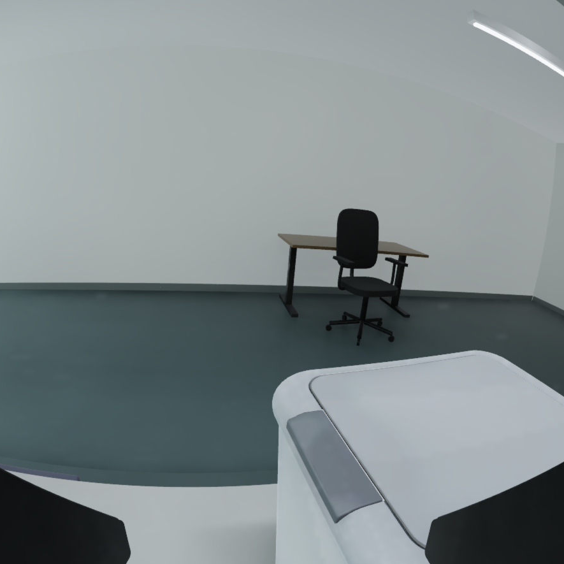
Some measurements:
### distance the spot at pixel 176,508 and the spot at pixel 66,428
(in cm) A rough figure will do. Answer in JSON.
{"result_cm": 150}

### Is the camera more than 20 cm away from the spot at pixel 176,508? Answer in JSON.
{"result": true}

### Pick the farther one: the spot at pixel 269,443 or the spot at pixel 186,554. Answer in JSON.
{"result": "spot at pixel 269,443"}

### Next: the spot at pixel 66,428 or the spot at pixel 290,471, which is closer to the camera? Answer in JSON.
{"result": "spot at pixel 290,471"}

### Looking at this photo, what's the depth of the spot at pixel 95,434? (in cm) A rough figure will do. Answer in JSON.
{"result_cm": 151}

### In this picture, how far from the camera is the spot at pixel 528,408? (in cm) A rough figure will do. Answer in JSON.
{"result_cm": 20}

